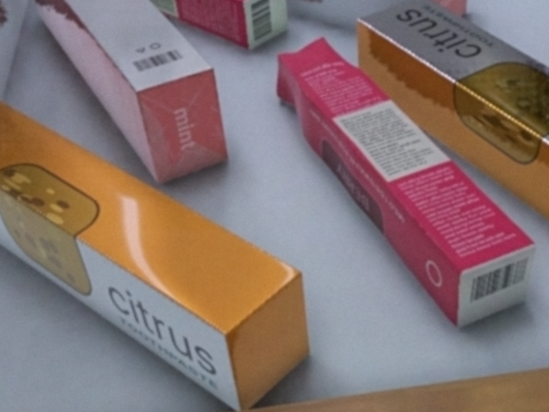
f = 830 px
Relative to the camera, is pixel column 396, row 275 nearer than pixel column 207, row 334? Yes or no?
No.
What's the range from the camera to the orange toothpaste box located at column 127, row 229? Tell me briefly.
It's roughly 31.5 cm from the lens.
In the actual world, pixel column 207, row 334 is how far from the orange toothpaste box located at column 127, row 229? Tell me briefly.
It comes to 5.9 cm.
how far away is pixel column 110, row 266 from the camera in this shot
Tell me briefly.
Roughly 30.7 cm.
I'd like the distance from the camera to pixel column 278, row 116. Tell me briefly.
Looks like 44.5 cm.
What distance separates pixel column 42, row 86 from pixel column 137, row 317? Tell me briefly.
About 21.7 cm.
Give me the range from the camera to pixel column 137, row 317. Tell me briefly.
Roughly 31.6 cm from the viewpoint.
